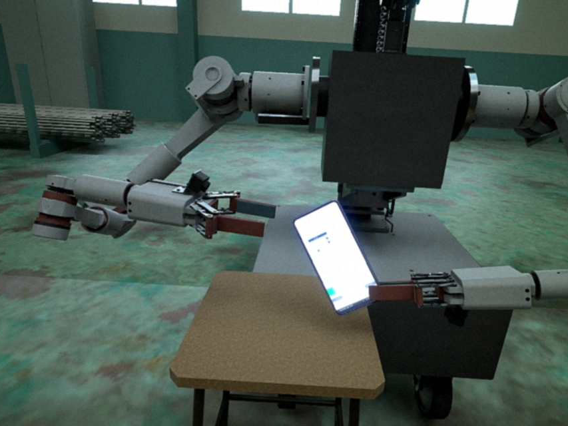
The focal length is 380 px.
Q: Estimate how far from the lens the low stool at (291, 323) is.
A: 60.9 cm
Q: Given pixel (472, 246) and the smartphone at (335, 255), return the one farther from the camera.
A: pixel (472, 246)
Q: How far does pixel (293, 251) lie from the point of view of this shot?
A: 95.3 cm
Q: Let me know the depth of pixel (209, 377).
A: 49.8 cm
Q: Estimate, in the real 3D scene, the distance from pixel (472, 246) to the smartphone at (335, 255).
A: 172.5 cm
Q: What's the depth of pixel (342, 192) in this frame?
A: 106.0 cm
Q: need distance pixel (50, 232) to the low stool at (291, 323)
A: 38.2 cm
